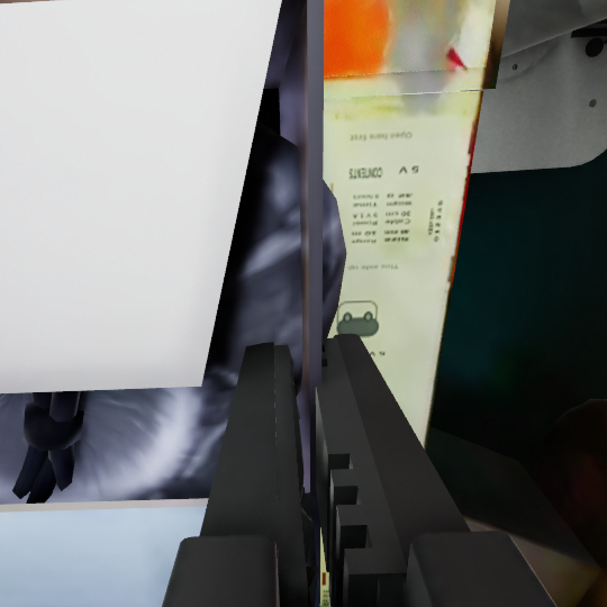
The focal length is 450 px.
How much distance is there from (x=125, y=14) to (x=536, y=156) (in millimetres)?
992

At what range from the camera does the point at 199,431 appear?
0.064 metres

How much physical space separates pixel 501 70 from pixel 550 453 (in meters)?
1.158

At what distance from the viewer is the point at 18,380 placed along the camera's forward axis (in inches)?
1.92

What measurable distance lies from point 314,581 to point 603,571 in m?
1.607

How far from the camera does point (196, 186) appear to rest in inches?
1.68

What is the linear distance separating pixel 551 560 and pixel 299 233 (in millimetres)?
1427

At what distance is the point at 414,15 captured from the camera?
1.296 feet

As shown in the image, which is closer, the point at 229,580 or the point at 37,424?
the point at 229,580

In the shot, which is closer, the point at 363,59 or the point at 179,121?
the point at 179,121

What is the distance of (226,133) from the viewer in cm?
4.1

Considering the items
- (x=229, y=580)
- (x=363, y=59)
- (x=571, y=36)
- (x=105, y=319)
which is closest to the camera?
(x=229, y=580)

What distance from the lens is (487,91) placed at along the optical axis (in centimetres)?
84.3

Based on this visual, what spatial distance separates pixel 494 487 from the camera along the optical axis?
131.4 centimetres

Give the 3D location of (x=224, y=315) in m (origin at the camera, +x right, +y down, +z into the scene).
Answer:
(-0.011, 0.002, 0.058)

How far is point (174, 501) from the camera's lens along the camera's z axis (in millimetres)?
58

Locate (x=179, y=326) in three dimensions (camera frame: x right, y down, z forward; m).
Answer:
(-0.014, 0.003, 0.048)
